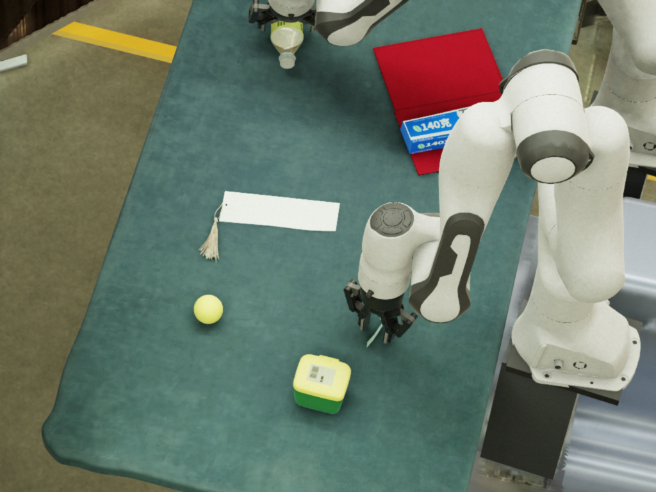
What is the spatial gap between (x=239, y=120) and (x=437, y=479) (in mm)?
818

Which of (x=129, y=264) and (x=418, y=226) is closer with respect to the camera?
(x=418, y=226)

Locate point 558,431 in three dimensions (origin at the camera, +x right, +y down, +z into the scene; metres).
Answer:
(0.411, 0.331, 4.475)

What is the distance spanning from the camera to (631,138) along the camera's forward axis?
457.2 centimetres

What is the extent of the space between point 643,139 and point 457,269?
2.367 ft

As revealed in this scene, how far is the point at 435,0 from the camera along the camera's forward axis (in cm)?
480.5

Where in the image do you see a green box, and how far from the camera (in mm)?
[320,385], 4223 mm

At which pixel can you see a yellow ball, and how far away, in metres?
(211, 307), 4.320 metres

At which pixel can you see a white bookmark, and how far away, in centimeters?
(242, 213), 449.4 centimeters

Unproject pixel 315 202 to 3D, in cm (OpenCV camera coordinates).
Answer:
(-2.3, -7.9, 451.8)

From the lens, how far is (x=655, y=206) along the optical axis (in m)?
4.53

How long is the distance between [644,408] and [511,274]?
1.425 ft

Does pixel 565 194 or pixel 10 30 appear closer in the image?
pixel 565 194

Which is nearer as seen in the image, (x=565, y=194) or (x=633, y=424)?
(x=565, y=194)

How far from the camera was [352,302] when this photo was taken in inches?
169.47

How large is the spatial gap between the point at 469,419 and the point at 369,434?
0.17 meters

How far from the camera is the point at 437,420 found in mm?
4278

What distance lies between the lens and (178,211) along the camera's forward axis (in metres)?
4.49

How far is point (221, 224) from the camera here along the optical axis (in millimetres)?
4479

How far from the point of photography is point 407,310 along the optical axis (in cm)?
440.1
